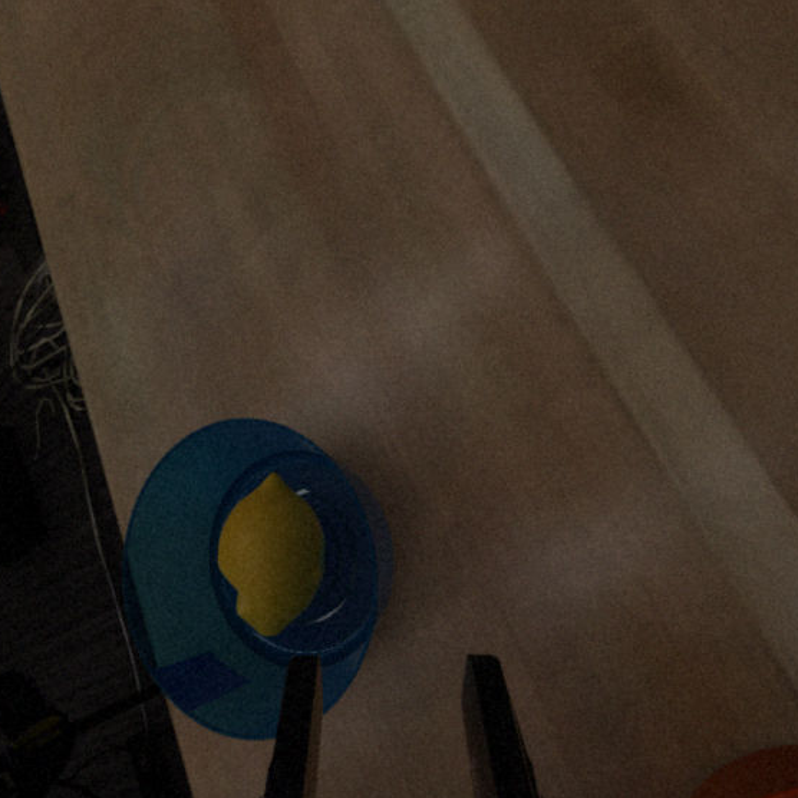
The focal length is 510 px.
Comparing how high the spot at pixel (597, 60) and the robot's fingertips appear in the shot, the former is higher.
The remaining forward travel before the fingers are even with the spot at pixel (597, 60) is 19 centimeters.
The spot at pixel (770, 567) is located 14 centimeters from the end effector's fingertips.
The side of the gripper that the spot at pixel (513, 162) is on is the right.
